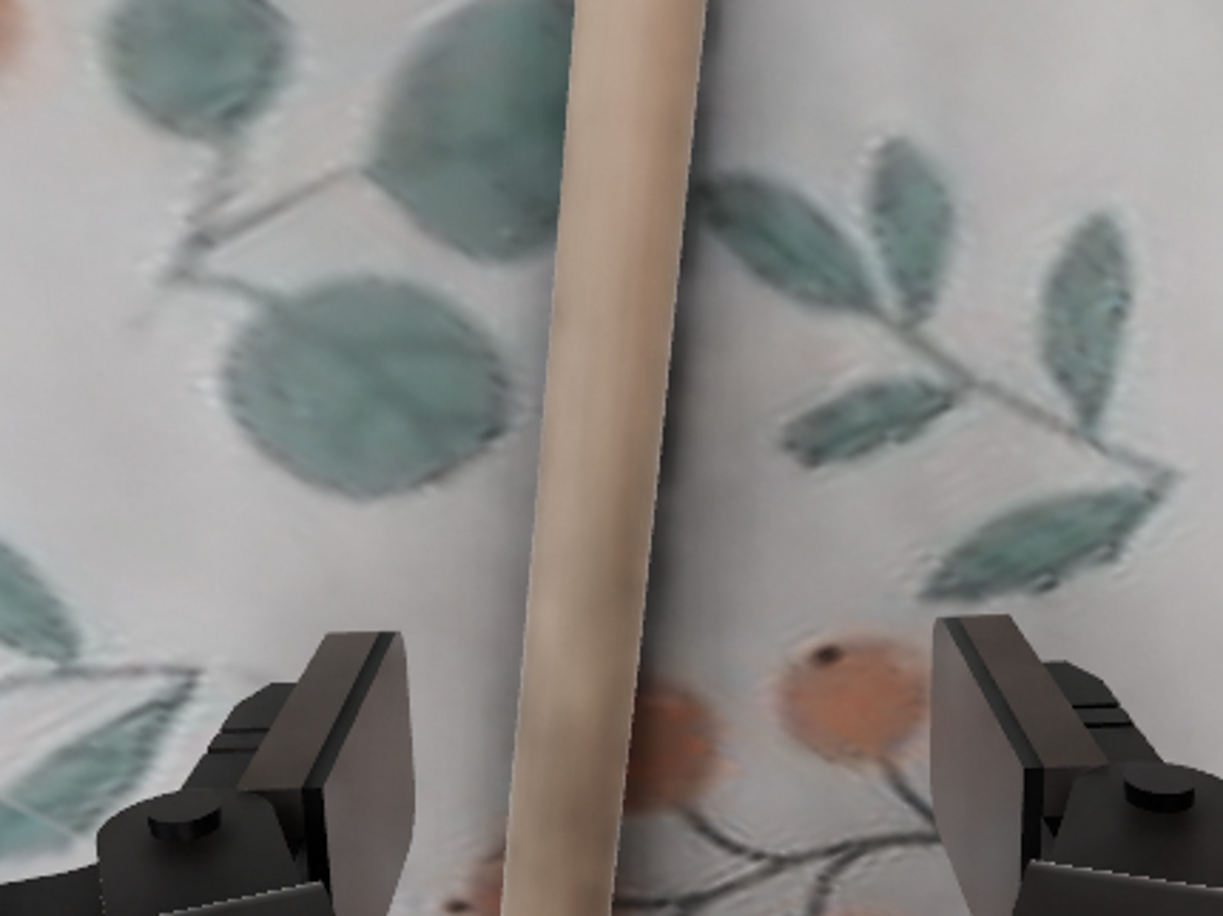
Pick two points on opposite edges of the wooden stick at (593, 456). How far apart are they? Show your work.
Actual size ≈ 1.5 cm
Edges: (540, 451), (659, 463)
Size in the image = sqrt((659 - 540)^2 + (463 - 451)^2) = 120 px
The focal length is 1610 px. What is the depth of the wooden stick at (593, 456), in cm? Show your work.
Depth = focal length * actual size / size in the image = 1610 * 1.5 / 120 = 20.1 cm
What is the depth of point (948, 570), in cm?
21.9
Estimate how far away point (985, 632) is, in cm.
14.8
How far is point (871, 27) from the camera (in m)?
0.20
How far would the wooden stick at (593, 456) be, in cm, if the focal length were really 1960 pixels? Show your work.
Depth = focal length * actual size / size in the image = 1960 * 1.5 / 120 = 24.5 cm
